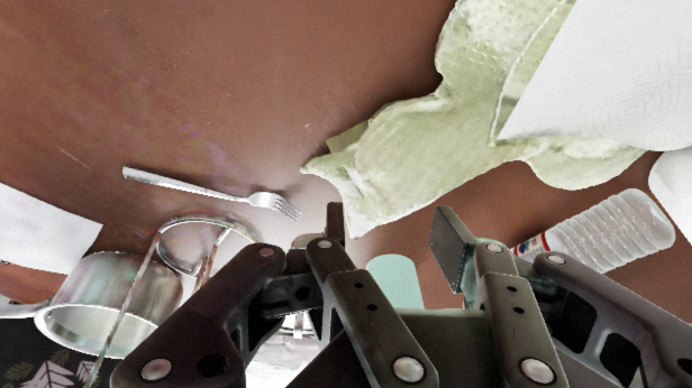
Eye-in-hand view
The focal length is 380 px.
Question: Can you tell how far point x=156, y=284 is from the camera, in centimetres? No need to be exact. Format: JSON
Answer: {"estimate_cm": 47}

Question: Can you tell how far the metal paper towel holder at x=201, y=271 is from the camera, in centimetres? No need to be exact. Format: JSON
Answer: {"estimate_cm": 46}

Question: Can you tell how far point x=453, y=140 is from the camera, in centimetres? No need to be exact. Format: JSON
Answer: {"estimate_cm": 29}

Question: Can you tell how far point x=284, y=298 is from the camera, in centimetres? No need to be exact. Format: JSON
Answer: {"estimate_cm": 12}

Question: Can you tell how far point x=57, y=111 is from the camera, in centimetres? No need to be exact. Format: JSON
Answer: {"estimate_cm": 33}

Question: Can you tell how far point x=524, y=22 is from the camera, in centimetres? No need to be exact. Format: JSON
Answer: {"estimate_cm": 24}

